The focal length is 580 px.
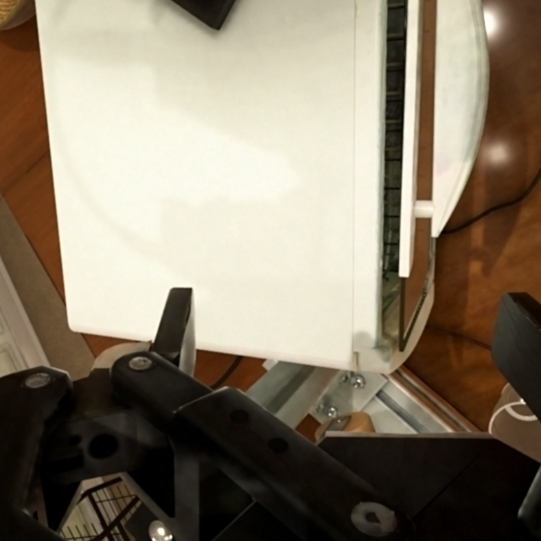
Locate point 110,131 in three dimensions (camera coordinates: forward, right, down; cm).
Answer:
(35.0, -9.8, -8.5)

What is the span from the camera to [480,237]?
47.2 cm

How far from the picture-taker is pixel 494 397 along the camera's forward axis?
0.50 meters

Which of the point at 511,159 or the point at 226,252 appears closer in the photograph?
the point at 226,252

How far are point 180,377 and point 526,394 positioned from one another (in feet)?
0.30

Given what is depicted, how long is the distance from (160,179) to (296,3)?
12.4cm

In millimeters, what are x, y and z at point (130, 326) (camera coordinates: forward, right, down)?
(376, -92, 37)

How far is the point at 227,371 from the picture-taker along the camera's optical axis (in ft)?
1.95

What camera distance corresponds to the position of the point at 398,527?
74 mm

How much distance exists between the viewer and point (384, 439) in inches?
3.99

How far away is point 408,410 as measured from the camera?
0.49 metres

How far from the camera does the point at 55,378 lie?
10.9 cm

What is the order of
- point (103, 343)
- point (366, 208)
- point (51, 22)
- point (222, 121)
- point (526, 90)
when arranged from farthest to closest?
point (103, 343) → point (526, 90) → point (51, 22) → point (222, 121) → point (366, 208)

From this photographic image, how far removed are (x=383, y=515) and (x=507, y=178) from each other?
0.43 metres

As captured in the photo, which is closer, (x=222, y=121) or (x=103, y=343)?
(x=222, y=121)

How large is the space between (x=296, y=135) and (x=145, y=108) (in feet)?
0.32

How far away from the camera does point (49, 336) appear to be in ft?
5.88

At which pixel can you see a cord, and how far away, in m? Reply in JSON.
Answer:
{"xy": [519, 200], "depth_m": 0.451}
